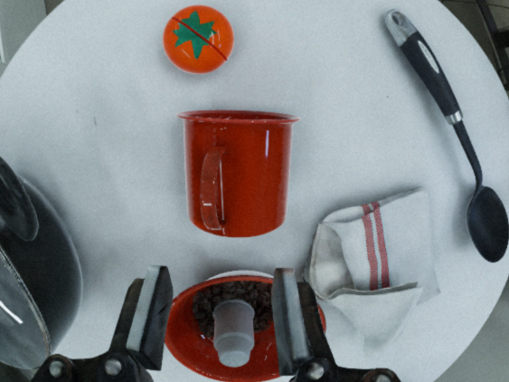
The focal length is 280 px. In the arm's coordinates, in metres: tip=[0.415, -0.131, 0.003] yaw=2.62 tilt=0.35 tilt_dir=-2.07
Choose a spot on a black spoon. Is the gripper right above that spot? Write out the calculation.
Black spoon: at (491, 238)
Where the gripper would land: (229, 211)
Error right in the picture ≈ 0.344 m
Error up in the picture ≈ -0.084 m
Picture right, in the arm's axes = (cos(yaw), sin(yaw)) = (cos(2.62), sin(2.62)) = (-0.867, 0.498)
Picture up, in the arm's axes = (-sin(yaw), cos(yaw)) = (-0.498, -0.867)
Move = error right × picture right + error up × picture up = 0.344 × (-0.867, 0.498) + (-0.084) × (-0.498, -0.867) = (-0.256, 0.244) m
New position = tip + move = (0.415, -0.131) + (-0.256, 0.244) = (0.159, 0.113) m
Length of the move = √((-0.256)² + 0.244²) = 0.354 m
Lined up (within 0.02 m)? 0.354 ≥ 0.02, so no
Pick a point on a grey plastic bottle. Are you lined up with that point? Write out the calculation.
Grey plastic bottle: at (225, 340)
Where the gripper would land: (229, 211)
Error right in the picture ≈ -0.006 m
Error up in the picture ≈ -0.138 m
Picture right, in the arm's axes = (cos(yaw), sin(yaw)) = (cos(2.62), sin(2.62)) = (-0.867, 0.498)
Picture up, in the arm's axes = (-sin(yaw), cos(yaw)) = (-0.498, -0.867)
Move = error right × picture right + error up × picture up = -0.006 × (-0.867, 0.498) + (-0.138) × (-0.498, -0.867) = (0.074, 0.117) m
New position = tip + move = (0.415, -0.131) + (0.074, 0.117) = (0.489, -0.014) m
Length of the move = √(0.074² + 0.117²) = 0.138 m
Lined up (within 0.02 m)? 0.138 ≥ 0.02, so no
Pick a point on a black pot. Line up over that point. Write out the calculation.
Black pot: at (23, 204)
Where the gripper would land: (229, 211)
Error right in the picture ≈ -0.142 m
Error up in the picture ≈ 0.007 m
Picture right, in the arm's axes = (cos(yaw), sin(yaw)) = (cos(2.62), sin(2.62)) = (-0.867, 0.498)
Picture up, in the arm's axes = (-sin(yaw), cos(yaw)) = (-0.498, -0.867)
Move = error right × picture right + error up × picture up = -0.142 × (-0.867, 0.498) + 0.007 × (-0.498, -0.867) = (0.120, -0.077) m
New position = tip + move = (0.415, -0.131) + (0.120, -0.077) = (0.535, -0.208) m
Length of the move = √(0.120² + (-0.077)²) = 0.143 m
Already lined up (within 0.02 m)? 0.143 ≥ 0.02, so no
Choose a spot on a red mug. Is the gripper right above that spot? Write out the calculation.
Red mug: at (245, 177)
Where the gripper would land: (229, 211)
Error right in the picture ≈ 0.010 m
Error up in the picture ≈ 0.022 m
Picture right, in the arm's axes = (cos(yaw), sin(yaw)) = (cos(2.62), sin(2.62)) = (-0.867, 0.498)
Picture up, in the arm's axes = (-sin(yaw), cos(yaw)) = (-0.498, -0.867)
Move = error right × picture right + error up × picture up = 0.010 × (-0.867, 0.498) + 0.022 × (-0.498, -0.867) = (-0.020, -0.014) m
New position = tip + move = (0.415, -0.131) + (-0.020, -0.014) = (0.395, -0.145) m
Length of the move = √((-0.020)² + (-0.014)²) = 0.024 m
Lined up (within 0.02 m)? 0.024 ≥ 0.02, so no
